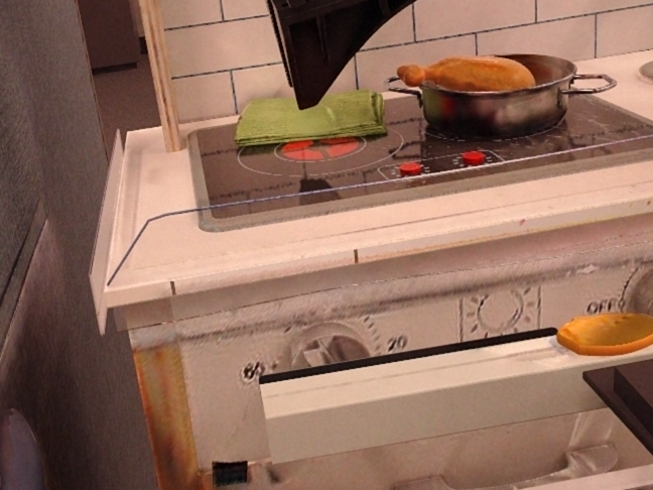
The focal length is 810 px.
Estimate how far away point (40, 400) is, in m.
0.561
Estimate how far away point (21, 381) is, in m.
0.518
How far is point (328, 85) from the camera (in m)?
0.515
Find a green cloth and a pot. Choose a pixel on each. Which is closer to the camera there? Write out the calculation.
Green cloth: at (279, 115), depth ≈ 58.5 cm
Pot: at (473, 107), depth ≈ 49.3 cm
Depths: 49.3 < 58.5
Closer to the camera: pot
